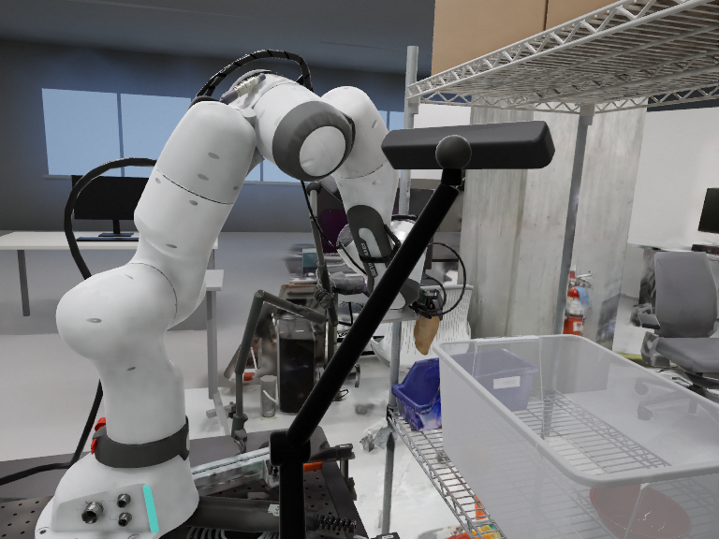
which nearer the spot at 457,28 or the spot at 599,49: the spot at 599,49
measured distance the spot at 599,49 to the spot at 325,268: 64 cm
the spot at 325,268 depth (from camera): 110 cm
depth order the spot at 328,465 vs the spot at 179,421 - farther: the spot at 328,465
distance from the spot at 280,458 to the spot at 179,421: 24 cm
depth order the spot at 271,476 vs the spot at 280,458 - farther: the spot at 271,476
